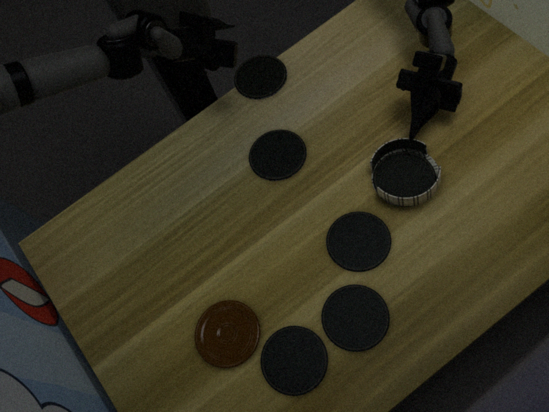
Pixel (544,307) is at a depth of 148 centimeters.
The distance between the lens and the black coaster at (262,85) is 104 centimeters.
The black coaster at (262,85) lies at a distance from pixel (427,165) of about 36 centimeters.
